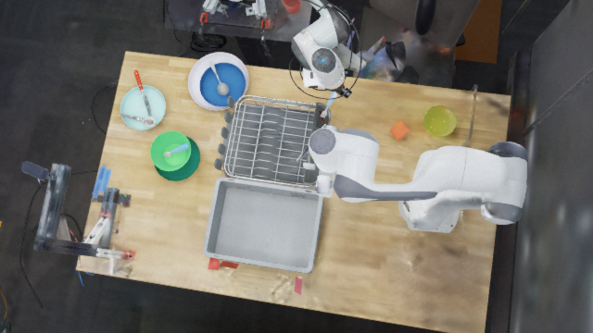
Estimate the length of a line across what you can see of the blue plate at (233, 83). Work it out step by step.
Actual size ≈ 18.4 cm
Endpoints: (199, 85), (245, 85)
Size in pixels = 245 - 199 = 46 px
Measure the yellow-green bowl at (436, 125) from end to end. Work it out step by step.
Actual size ≈ 12.1 cm
Endpoints: (423, 121), (456, 121)
Size in pixels = 456 - 423 = 33 px
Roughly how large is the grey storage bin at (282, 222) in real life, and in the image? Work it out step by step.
Actual size ≈ 39.9 cm
Endpoints: (209, 216), (319, 233)
Size in pixels = √((319 - 209)² + (233 - 216)²) = 111 px
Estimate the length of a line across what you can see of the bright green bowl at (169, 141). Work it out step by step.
Actual size ≈ 15.5 cm
Endpoints: (170, 130), (170, 171)
Size in pixels = 171 - 130 = 41 px
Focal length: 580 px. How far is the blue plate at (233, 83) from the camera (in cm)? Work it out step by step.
Depth = focal length · actual size / size in pixels = 580 · 18.4 / 46 = 232.0 cm
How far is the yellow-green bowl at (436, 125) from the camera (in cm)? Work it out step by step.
Depth = focal length · actual size / size in pixels = 580 · 12.1 / 33 = 212.7 cm
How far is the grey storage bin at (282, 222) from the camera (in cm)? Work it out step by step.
Depth = focal length · actual size / size in pixels = 580 · 39.9 / 111 = 208.5 cm
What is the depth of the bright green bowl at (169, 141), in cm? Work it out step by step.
Depth = focal length · actual size / size in pixels = 580 · 15.5 / 41 = 219.3 cm
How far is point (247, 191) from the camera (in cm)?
222.6
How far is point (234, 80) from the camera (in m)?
2.320
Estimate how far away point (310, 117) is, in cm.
222.8
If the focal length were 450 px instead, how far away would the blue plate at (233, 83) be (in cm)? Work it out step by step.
Depth = focal length · actual size / size in pixels = 450 · 18.4 / 46 = 180.0 cm
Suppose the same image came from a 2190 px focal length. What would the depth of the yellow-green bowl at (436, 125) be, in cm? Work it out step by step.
Depth = focal length · actual size / size in pixels = 2190 · 12.1 / 33 = 803.0 cm
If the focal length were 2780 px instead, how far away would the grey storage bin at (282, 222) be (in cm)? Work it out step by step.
Depth = focal length · actual size / size in pixels = 2780 · 39.9 / 111 = 999.3 cm
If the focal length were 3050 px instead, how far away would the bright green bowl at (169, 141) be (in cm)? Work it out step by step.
Depth = focal length · actual size / size in pixels = 3050 · 15.5 / 41 = 1153.0 cm
